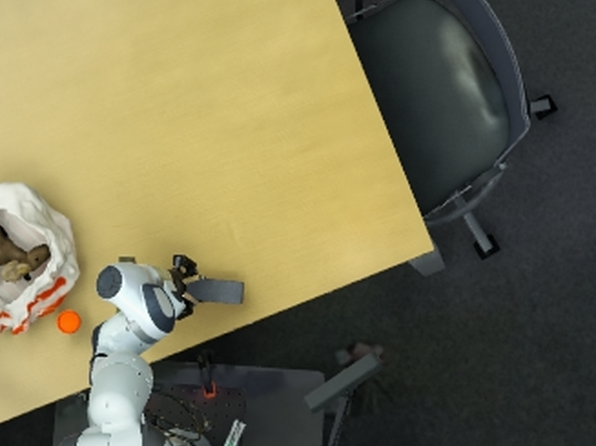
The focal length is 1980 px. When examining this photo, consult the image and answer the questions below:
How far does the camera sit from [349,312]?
209.78 inches

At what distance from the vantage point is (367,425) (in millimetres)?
5304

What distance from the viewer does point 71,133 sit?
14.459 feet

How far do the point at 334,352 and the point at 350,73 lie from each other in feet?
3.89

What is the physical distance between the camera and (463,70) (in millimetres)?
4566

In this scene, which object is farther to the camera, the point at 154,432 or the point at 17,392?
the point at 17,392

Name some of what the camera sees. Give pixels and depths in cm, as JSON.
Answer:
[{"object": "chair", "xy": [438, 119], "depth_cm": 456.6}]

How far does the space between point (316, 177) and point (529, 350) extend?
1178 mm

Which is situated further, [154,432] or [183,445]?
[183,445]

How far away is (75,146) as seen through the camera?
440.5cm

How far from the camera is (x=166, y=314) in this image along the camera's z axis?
13.194 feet

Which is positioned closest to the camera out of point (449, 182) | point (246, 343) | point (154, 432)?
point (154, 432)

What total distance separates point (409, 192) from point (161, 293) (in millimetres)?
626

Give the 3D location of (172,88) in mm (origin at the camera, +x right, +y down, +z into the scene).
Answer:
(-278, -298, 4390)

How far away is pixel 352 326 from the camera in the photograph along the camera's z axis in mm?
5325

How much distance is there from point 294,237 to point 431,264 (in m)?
0.64

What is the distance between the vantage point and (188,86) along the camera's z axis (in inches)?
172.70

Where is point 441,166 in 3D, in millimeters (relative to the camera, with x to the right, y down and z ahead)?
(331, -130, 4557)
